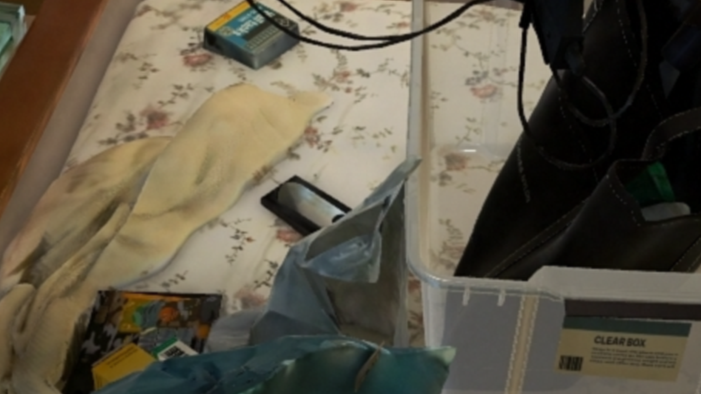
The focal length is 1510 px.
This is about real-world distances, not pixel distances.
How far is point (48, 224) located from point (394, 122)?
430 mm

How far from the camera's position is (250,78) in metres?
1.818

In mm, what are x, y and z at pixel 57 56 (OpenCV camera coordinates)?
(-318, -153, 1656)

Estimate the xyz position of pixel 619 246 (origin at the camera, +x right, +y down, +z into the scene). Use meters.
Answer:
(0.223, 0.041, 1.239)

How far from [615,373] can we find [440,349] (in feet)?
0.767

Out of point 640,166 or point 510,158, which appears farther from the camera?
point 510,158

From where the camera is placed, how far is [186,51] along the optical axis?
186.4 centimetres

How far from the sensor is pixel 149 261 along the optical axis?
1557 mm

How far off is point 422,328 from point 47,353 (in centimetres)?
37.4

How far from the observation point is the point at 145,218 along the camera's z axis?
1.590m

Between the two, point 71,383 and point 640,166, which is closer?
point 640,166

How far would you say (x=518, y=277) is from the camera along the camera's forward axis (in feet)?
4.444

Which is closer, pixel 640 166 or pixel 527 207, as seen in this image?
pixel 640 166

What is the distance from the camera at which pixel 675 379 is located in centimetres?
132.3

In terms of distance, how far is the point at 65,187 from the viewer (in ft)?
5.343

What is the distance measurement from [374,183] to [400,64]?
20.8 cm

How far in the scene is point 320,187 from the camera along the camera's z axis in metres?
1.682
